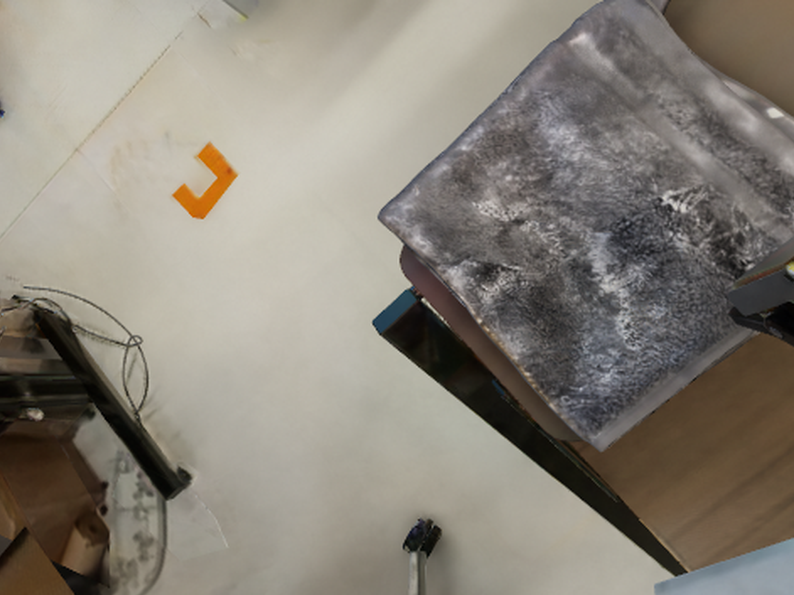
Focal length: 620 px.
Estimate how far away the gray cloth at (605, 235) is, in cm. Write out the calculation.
Actual span ≈ 17.9 cm
Edges: (495, 345), (753, 90)
Span in pixels = sqrt((753 - 495)^2 + (345 - 90)^2) = 363 px
Depth = focal length * actual span / span in pixels = 620 * 17.9 / 363 = 30.6 cm
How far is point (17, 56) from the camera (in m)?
1.66
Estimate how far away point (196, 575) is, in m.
1.32
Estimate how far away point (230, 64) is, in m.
1.42
